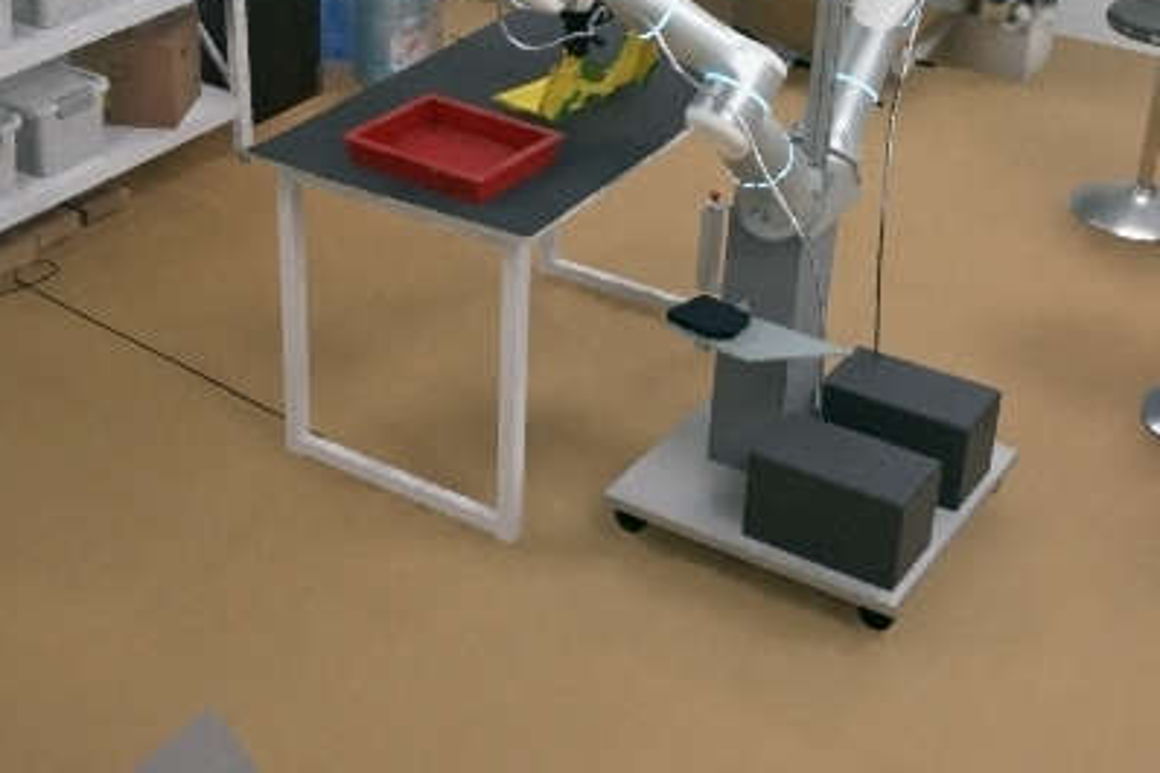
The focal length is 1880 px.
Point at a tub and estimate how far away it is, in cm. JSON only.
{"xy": [418, 129], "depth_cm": 392.7}
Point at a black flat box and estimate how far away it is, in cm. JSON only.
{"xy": [700, 313], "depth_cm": 365.8}
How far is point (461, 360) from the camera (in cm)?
455.4
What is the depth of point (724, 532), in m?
3.733
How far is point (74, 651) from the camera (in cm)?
357.7
